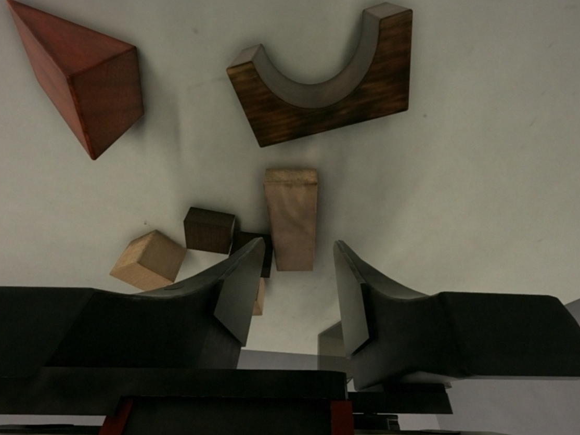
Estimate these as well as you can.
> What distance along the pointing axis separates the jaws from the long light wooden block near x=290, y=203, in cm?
Approx. 1.1 cm.
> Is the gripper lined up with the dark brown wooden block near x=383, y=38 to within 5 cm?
no
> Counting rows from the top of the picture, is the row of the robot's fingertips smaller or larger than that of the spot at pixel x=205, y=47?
The row number is larger for the robot's fingertips.
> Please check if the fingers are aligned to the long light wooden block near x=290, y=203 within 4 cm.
yes
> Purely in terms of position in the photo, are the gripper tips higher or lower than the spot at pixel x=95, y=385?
In the photo, the gripper tips appear higher than the spot at pixel x=95, y=385.
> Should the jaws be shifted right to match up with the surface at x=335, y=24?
yes
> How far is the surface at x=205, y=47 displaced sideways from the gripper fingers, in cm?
Approximately 3.7 cm to the left.
